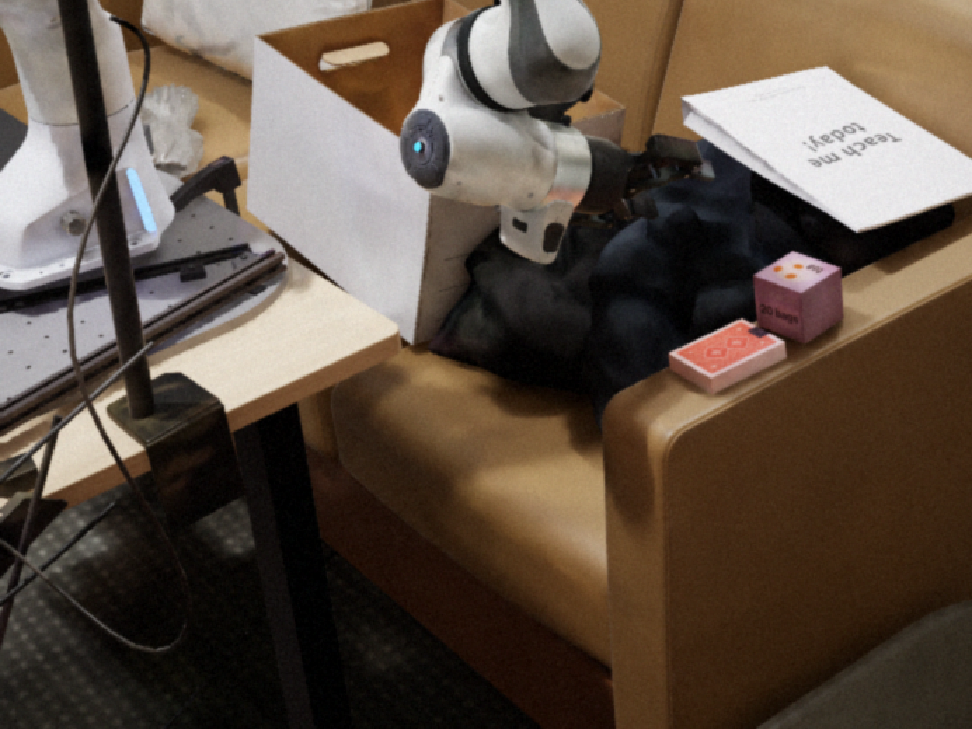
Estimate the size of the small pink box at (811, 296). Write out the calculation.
Real size ≈ 8.7 cm
Edges: (756, 300), (842, 294)
Size in the image = √((842 − 756)² + (300 − 294)²) = 86 px
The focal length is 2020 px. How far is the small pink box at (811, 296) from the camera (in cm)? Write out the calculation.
Depth = focal length × real size ÷ size in the image = 2020 × 8.7 ÷ 86 = 204.3 cm
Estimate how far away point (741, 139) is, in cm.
221.6
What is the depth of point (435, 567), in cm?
248.2
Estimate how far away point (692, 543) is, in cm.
197.8
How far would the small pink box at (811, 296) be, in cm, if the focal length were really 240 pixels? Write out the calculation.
Depth = focal length × real size ÷ size in the image = 240 × 8.7 ÷ 86 = 24.3 cm
